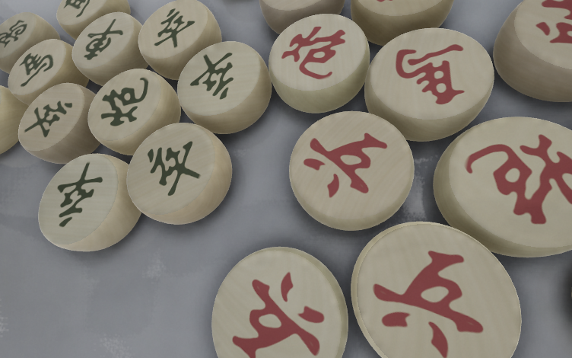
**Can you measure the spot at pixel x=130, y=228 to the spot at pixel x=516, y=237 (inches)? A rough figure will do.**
5

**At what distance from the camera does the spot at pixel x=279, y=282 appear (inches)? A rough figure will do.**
3

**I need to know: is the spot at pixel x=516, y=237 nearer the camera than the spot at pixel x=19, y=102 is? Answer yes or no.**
yes

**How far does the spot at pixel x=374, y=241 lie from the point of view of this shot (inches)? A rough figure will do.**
3

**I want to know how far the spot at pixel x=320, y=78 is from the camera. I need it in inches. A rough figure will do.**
4

